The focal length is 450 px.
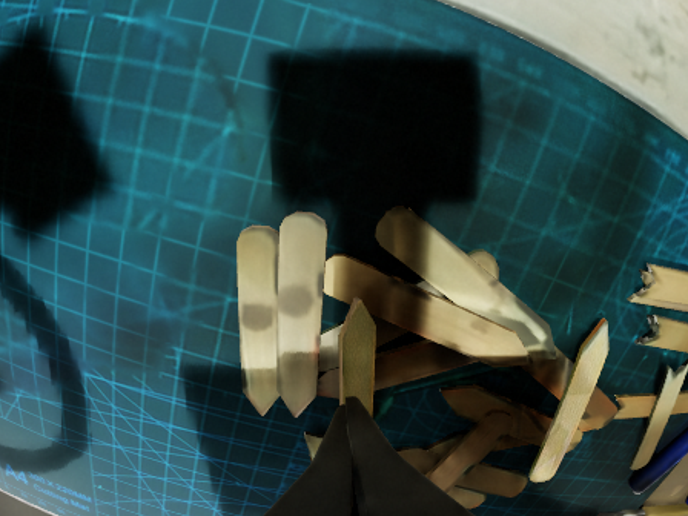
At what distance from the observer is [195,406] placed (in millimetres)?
125

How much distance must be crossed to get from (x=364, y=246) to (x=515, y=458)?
0.097 m

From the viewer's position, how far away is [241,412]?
0.415 ft

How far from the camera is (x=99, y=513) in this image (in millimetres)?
150

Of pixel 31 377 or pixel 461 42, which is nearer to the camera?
pixel 461 42

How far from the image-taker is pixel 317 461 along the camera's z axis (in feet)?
0.245

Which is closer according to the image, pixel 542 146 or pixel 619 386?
pixel 542 146

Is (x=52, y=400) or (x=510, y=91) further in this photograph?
(x=52, y=400)

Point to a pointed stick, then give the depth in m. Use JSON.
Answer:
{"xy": [418, 317], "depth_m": 0.108}

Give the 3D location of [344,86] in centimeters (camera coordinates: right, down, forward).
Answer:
(0.0, -3.8, 9.3)

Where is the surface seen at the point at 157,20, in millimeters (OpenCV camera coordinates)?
(-42, -55, 86)

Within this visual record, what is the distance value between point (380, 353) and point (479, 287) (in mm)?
32

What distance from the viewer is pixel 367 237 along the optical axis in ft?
0.350

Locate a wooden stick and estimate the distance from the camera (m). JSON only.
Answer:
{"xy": [350, 340], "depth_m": 0.105}

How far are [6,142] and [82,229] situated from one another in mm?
34

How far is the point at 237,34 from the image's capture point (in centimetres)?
8.8

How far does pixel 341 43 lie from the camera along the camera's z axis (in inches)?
3.53

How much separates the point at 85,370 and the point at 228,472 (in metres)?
0.059

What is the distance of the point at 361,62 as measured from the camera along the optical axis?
0.091 meters
